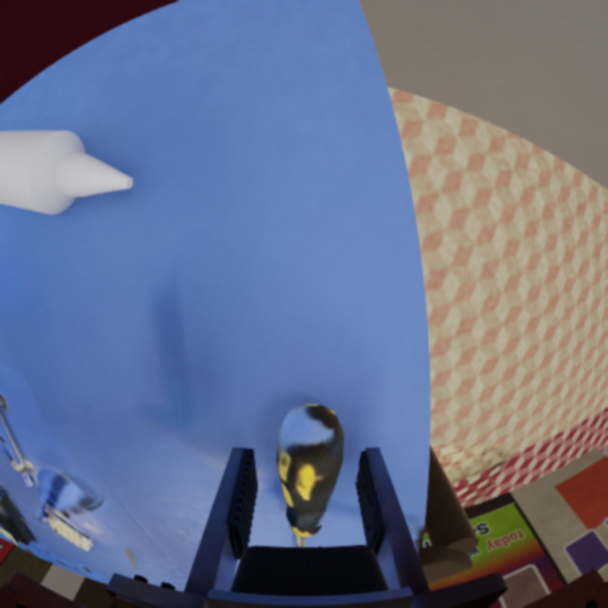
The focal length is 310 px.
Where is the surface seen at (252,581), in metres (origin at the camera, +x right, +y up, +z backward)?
(-0.008, -0.041, -0.033)

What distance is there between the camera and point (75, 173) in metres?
0.08

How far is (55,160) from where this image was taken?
0.08 metres

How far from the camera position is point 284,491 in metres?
0.12

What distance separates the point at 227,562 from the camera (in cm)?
7.2

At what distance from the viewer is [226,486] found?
96 mm

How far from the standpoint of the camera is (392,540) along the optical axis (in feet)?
0.24

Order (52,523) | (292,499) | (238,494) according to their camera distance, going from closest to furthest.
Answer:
(238,494)
(292,499)
(52,523)

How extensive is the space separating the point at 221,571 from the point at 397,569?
0.05 meters

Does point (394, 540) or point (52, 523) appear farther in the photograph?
point (52, 523)

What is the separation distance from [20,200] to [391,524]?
0.17 metres

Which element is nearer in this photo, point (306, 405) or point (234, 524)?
point (234, 524)

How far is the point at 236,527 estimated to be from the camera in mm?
80

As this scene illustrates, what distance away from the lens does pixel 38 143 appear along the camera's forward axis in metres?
0.07

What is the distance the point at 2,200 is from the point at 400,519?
192mm

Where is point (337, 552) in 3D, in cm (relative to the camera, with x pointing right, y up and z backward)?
(0.6, -4.2, -4.1)
